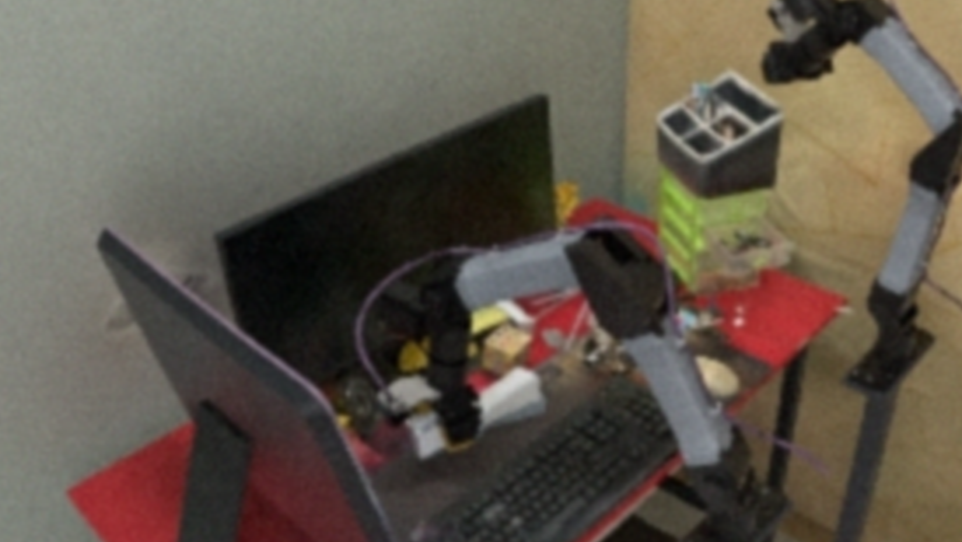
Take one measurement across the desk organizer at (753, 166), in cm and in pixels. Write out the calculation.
Actual span ≈ 21.7 cm
Opposite edges: (658, 134), (779, 134)
Span in pixels = 779 - 658 = 121 px
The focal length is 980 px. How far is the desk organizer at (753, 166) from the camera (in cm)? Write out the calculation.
Distance = focal length · actual span / span in pixels = 980 · 21.7 / 121 = 175.8 cm
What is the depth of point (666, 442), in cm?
138.7
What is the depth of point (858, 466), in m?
1.705
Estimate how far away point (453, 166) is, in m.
1.454
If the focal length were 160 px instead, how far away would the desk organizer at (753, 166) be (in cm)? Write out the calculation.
Distance = focal length · actual span / span in pixels = 160 · 21.7 / 121 = 28.7 cm
